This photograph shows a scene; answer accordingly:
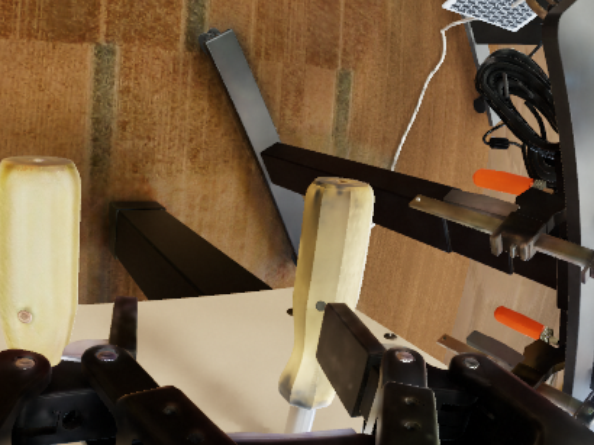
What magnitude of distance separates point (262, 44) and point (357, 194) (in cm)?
93.8

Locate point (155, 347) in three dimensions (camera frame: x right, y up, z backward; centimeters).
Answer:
(-11.4, -10.6, -41.3)

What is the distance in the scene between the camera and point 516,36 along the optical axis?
4.206 feet

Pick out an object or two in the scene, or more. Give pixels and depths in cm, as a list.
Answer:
- clamp (535, 219): 46.2 cm
- board (478, 2): 89.4 cm

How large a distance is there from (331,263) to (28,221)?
0.475ft

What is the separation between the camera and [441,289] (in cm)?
168.4

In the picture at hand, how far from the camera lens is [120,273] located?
105.6 cm

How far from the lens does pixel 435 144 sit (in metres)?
1.491

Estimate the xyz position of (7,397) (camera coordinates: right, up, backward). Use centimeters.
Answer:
(-5.3, -3.6, -8.5)

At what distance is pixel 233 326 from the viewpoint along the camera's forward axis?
476 millimetres

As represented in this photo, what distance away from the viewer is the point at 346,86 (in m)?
1.259

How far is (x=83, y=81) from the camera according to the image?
90.6cm

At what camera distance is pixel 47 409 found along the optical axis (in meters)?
0.099
